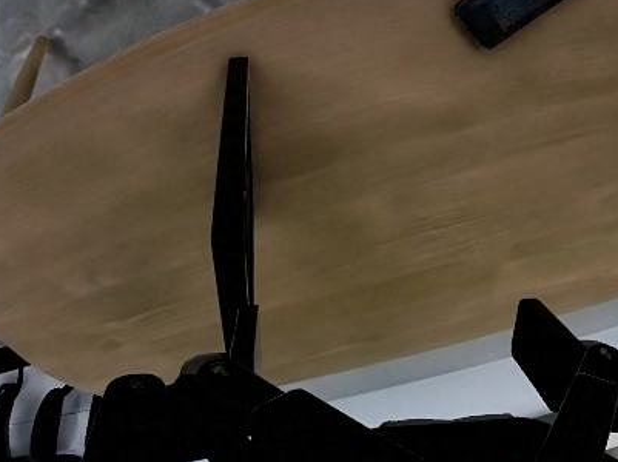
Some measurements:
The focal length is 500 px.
Align with the remote control located at (503, 2): left or right? Answer: Right.
For alignment with the remote control located at (503, 2), how much vertical motion in the tool frame does the gripper need? Measure in millimetres. Answer: Up 151 mm.
Pixel (133, 83) is the target. How far do I shift sideways and vertically to align? Measure in millimetres. Answer: Left 154 mm, up 82 mm.
In the left-right direction, how far is pixel (441, 219) from the fingers? Measure in millimetres. Answer: Right 118 mm.
